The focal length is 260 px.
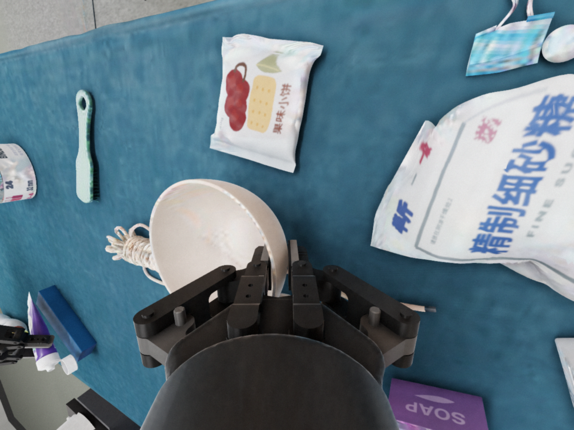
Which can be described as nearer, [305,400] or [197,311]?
[305,400]

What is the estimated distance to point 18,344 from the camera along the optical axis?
0.470 meters

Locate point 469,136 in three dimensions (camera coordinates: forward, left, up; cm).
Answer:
(15.2, -10.5, 4.5)

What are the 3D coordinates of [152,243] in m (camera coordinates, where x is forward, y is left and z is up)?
(0.218, 0.111, -0.024)

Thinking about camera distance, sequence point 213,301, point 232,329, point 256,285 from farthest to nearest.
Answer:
point 213,301
point 256,285
point 232,329

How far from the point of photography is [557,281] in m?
0.154

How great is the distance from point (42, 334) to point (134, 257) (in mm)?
365

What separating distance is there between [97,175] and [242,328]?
40.9cm

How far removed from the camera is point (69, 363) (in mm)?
505

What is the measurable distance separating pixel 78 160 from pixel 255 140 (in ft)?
1.036

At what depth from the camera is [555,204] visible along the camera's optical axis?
13.7cm

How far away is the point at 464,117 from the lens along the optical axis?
6.09 inches

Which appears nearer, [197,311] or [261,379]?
[261,379]

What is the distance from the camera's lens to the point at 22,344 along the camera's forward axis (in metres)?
0.473

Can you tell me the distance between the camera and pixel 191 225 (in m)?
0.238

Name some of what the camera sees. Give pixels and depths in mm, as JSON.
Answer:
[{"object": "green utensil", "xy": [83, 174], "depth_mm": 387}, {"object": "blue box", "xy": [66, 320], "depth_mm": 542}, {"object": "coiled rope", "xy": [134, 243], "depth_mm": 346}, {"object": "white snack packet", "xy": [280, 87], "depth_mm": 209}, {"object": "purple toothpaste tube", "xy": [50, 354], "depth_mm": 498}]

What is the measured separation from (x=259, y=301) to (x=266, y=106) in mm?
162

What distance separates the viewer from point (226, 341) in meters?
0.073
